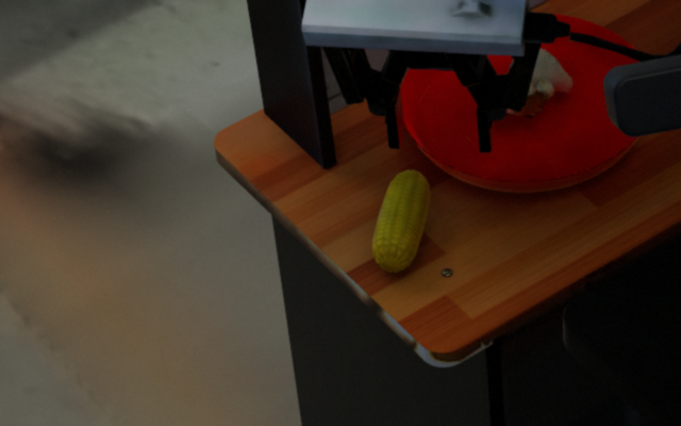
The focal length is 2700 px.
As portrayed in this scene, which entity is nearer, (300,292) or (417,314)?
(417,314)

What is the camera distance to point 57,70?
2.923 m

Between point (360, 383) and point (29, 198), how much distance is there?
0.809 m

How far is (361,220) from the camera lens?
1.877 metres

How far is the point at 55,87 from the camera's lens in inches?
114.27

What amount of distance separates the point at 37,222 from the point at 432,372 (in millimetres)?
915

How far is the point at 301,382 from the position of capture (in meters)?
2.168

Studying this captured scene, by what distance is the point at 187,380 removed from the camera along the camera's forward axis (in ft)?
8.435

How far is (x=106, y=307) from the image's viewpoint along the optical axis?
265.3cm

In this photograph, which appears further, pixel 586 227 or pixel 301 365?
pixel 301 365

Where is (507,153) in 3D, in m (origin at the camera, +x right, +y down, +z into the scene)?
(0.118, -0.042, 1.908)

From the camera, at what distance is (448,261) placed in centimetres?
184.2

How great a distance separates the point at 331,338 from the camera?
6.772 ft

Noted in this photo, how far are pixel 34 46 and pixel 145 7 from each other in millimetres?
130

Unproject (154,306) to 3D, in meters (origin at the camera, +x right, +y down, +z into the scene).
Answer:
(-0.182, 0.091, 2.648)

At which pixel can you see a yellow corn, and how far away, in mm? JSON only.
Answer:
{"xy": [413, 199], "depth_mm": 1845}

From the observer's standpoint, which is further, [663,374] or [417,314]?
[417,314]

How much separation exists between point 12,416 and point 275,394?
0.251m
